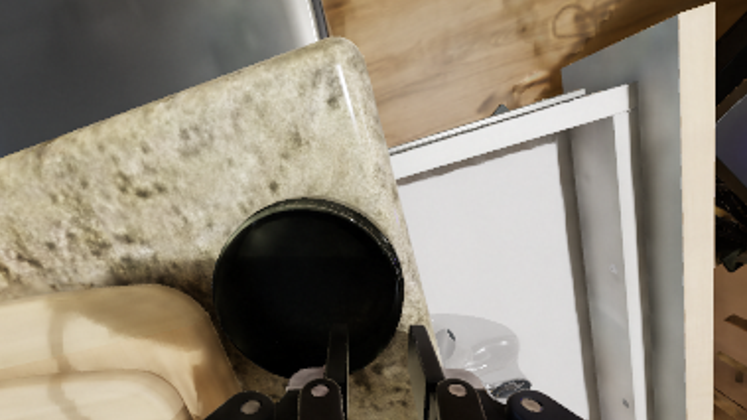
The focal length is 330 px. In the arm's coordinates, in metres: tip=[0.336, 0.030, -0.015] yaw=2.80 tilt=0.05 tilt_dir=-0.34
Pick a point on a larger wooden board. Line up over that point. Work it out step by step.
Larger wooden board: pixel (196, 359)
Going straight down, the gripper lands at: (378, 297)
Error right in the picture ≈ -0.104 m
Error up in the picture ≈ -0.035 m
Picture right, in the arm's axes = (cos(yaw), sin(yaw)) = (cos(2.80), sin(2.80)) = (-0.942, 0.335)
Picture up, in the arm's axes = (-sin(yaw), cos(yaw)) = (-0.335, -0.942)
Move = error right × picture right + error up × picture up = -0.104 × (-0.942, 0.335) + (-0.035) × (-0.335, -0.942) = (0.110, -0.002) m
Goal = tip + move = (0.336, 0.030) + (0.110, -0.002) = (0.446, 0.028) m
Distance to move = √(0.110² + (-0.002)²) = 0.110 m
Lined up already (within 0.02 m)? 0.110 ≥ 0.02, so no
